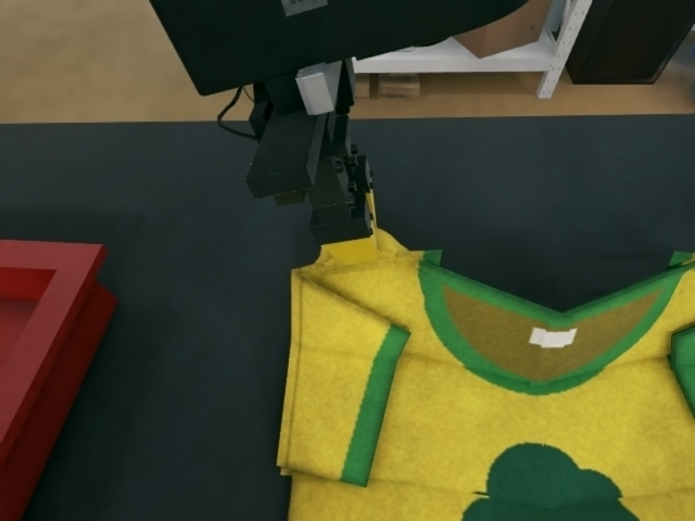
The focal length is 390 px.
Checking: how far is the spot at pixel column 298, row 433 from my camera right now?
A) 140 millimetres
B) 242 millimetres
B
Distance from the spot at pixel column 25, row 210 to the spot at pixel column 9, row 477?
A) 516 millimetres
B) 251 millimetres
B
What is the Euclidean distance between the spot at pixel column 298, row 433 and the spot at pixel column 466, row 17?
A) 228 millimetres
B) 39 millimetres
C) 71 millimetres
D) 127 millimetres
A
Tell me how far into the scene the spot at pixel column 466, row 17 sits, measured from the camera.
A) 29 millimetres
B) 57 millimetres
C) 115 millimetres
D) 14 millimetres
C
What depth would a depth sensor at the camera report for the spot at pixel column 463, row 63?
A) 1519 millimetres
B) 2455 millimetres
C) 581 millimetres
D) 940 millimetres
A
